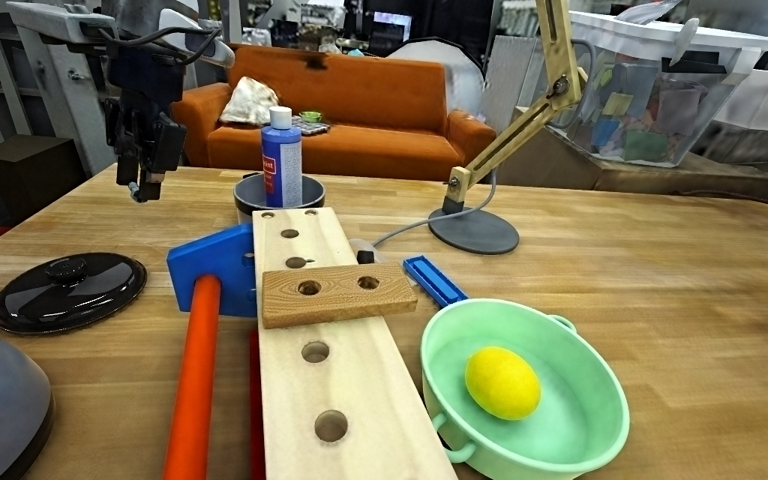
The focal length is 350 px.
From where the camera stands, is the black pot lid or the toy lemon closer?
The toy lemon
How much distance separates the camera from the wooden plank?
Around 196 millimeters
Longest side of the wooden plank — how long?
Around 89 millimeters
Measure how far the wooden plank @ (334, 303) and the blue bottle @ (280, 185) are from each other.
Around 310 millimeters
